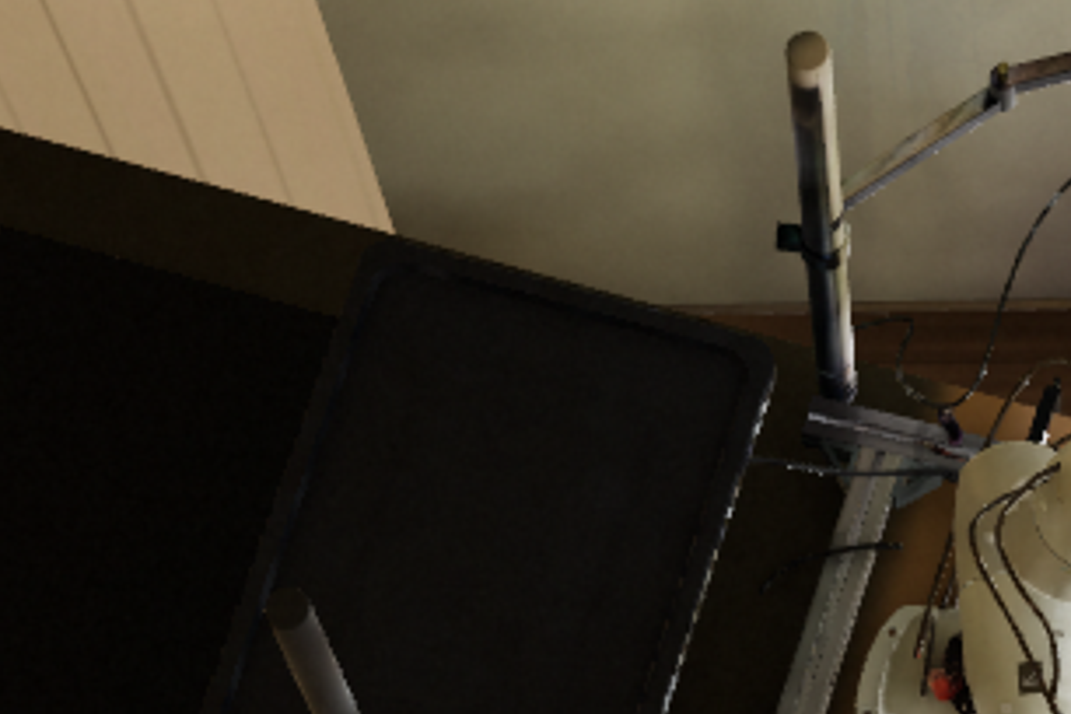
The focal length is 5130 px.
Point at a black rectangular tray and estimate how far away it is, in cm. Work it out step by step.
Pixel: (551, 565)
Edges: (280, 485), (695, 621)
Size in pixels = sqrt((695 - 280)**2 + (621 - 485)**2) = 437 px
Actual size ~ 39.2 cm
Distance from the camera = focal length * actual size / size in pixels = 5130 * 39.2 / 437 = 460.2 cm
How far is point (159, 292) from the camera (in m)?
4.776
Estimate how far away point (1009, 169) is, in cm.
528.8
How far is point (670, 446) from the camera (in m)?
4.541
